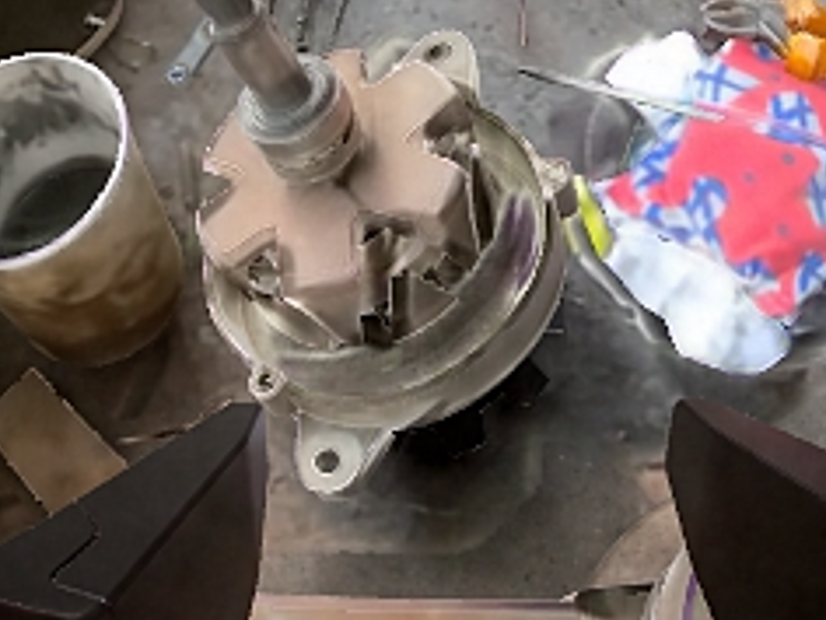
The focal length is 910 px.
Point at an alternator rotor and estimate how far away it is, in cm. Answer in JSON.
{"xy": [369, 215], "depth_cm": 28.2}
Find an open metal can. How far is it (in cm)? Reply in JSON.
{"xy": [89, 292], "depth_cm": 31.7}
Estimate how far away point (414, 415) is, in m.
0.302
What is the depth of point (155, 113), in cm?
42.3
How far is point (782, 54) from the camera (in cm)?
38.3
